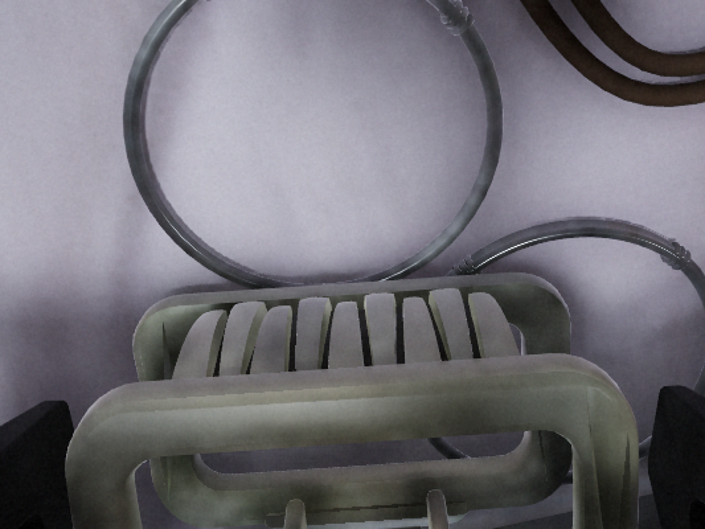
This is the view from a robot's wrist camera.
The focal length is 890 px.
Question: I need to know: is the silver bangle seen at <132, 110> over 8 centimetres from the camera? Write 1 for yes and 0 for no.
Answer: 1

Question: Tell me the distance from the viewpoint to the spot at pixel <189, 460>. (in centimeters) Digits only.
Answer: 12.1

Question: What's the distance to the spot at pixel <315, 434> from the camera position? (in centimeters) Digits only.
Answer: 8.8

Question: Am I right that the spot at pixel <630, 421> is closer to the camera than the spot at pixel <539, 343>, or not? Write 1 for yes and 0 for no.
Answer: 1

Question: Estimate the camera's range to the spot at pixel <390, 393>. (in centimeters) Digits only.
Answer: 8.8

